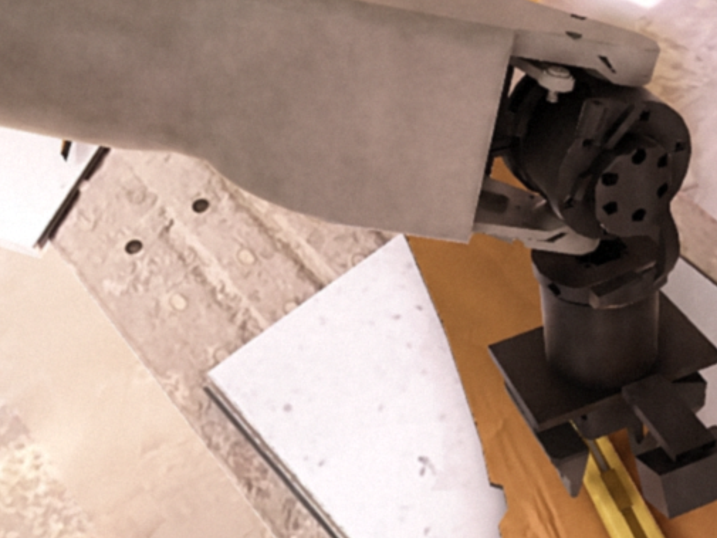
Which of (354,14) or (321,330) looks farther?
(321,330)

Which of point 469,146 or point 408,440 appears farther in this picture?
point 408,440

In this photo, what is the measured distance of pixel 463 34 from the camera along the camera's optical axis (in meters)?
0.329

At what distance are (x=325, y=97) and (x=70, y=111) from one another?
111mm

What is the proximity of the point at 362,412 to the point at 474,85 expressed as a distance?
0.287 m

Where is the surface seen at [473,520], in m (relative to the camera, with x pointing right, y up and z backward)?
(0.072, -0.156, -0.521)

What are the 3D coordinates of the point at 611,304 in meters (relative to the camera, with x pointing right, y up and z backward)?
(0.112, -0.015, -0.373)

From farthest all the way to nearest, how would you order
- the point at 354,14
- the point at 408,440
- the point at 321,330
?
the point at 321,330, the point at 408,440, the point at 354,14

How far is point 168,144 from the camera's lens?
0.386 meters

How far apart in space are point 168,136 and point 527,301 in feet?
0.959

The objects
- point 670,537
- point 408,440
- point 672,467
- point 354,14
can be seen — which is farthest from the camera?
point 408,440

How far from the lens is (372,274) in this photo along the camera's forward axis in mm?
628

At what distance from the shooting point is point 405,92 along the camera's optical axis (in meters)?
0.340

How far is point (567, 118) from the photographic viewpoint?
347 mm

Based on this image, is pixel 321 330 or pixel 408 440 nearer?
pixel 408 440

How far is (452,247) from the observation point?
614mm

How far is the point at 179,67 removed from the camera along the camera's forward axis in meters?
0.359

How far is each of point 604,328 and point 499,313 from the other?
18.9 cm

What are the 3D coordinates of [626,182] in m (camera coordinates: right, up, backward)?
(0.106, 0.034, -0.338)

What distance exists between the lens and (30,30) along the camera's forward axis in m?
0.361

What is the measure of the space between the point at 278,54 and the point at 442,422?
0.294 m

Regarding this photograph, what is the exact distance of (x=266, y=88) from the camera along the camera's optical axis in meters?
0.351

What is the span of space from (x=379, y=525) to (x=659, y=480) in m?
0.218
